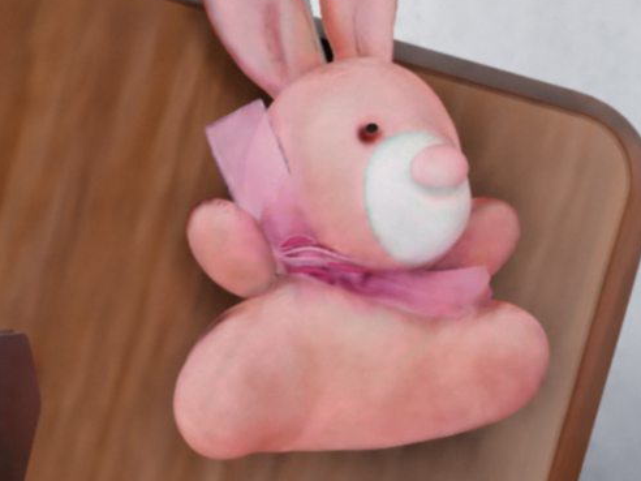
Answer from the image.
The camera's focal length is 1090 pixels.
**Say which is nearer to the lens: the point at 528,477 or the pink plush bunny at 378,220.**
It's the pink plush bunny at 378,220.

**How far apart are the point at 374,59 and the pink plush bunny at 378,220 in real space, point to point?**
Straight line: 3.0 centimetres.

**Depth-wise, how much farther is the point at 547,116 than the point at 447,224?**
Around 3.3 centimetres deeper.

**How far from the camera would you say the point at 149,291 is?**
Its depth is about 18.6 centimetres.

